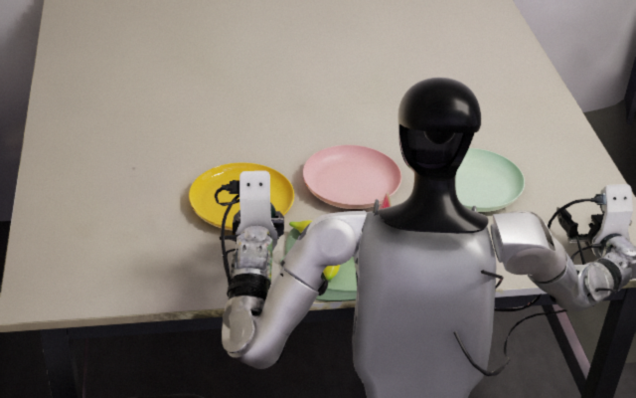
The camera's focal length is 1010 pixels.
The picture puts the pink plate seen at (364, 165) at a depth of 202 cm.
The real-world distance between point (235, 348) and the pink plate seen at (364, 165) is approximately 69 cm.
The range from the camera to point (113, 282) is 174 cm.
